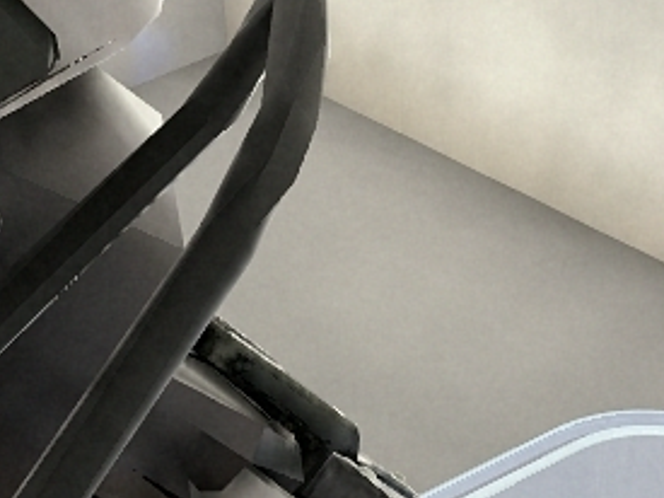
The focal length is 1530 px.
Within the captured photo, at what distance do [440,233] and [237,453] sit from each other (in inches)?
14.48

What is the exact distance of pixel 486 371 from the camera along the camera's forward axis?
0.501 metres

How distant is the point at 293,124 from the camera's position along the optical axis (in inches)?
5.78

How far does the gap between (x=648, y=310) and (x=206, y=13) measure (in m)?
0.274

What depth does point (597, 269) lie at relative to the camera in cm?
54.8

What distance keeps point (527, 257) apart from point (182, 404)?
360mm

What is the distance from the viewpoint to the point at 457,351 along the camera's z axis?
51.1 centimetres

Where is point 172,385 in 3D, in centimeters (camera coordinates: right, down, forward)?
(-2.2, 1.9, 20.8)

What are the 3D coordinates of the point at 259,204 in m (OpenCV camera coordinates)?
(-0.007, -0.004, 0.140)

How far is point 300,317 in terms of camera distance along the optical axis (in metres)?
0.532

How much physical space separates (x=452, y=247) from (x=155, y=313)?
43.4 cm

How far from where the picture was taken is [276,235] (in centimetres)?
57.8

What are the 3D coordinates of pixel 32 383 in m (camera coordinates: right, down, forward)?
(-0.038, 0.017, 0.193)

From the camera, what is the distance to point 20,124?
0.192 m

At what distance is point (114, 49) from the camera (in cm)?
13.6

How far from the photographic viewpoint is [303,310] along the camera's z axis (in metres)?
0.535
